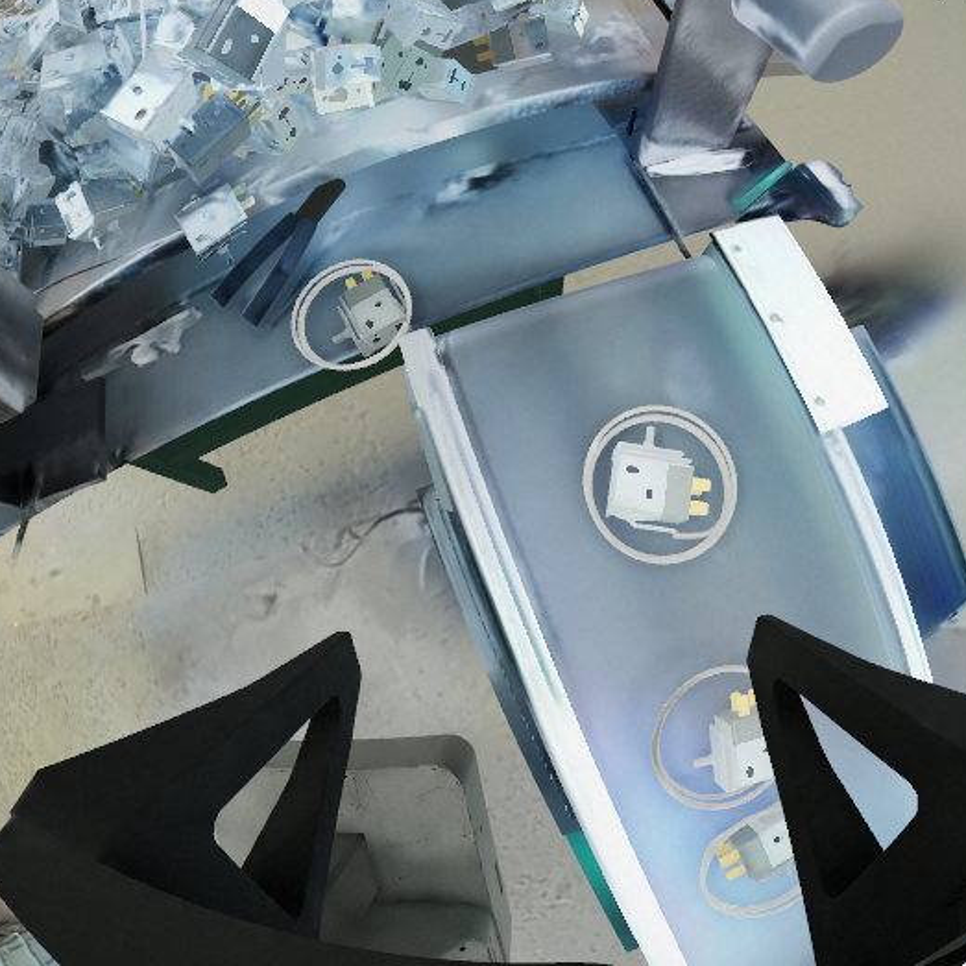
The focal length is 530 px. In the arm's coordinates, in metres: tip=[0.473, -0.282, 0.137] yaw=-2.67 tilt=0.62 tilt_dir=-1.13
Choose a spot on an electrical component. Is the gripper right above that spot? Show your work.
Electrical component: at (745, 745)
Going straight down, the gripper lands at: (539, 609)
Error right in the picture ≈ 0.107 m
Error up in the picture ≈ -0.081 m
Picture right, in the arm's axes = (cos(yaw), sin(yaw)) = (cos(-2.67), sin(-2.67)) = (-0.891, -0.454)
Picture up, in the arm's axes = (-sin(yaw), cos(yaw)) = (0.454, -0.891)
Move = error right · picture right + error up · picture up = 0.107 · (-0.891, -0.454) + (-0.081) · (0.454, -0.891) = (-0.132, 0.024) m
Target = tip + move = (0.473, -0.282) + (-0.132, 0.024) = (0.341, -0.258) m
Length of the move = √((-0.132)² + 0.024²) = 0.134 m
Lined up (within 0.02 m)? 0.134 ≥ 0.02, so no
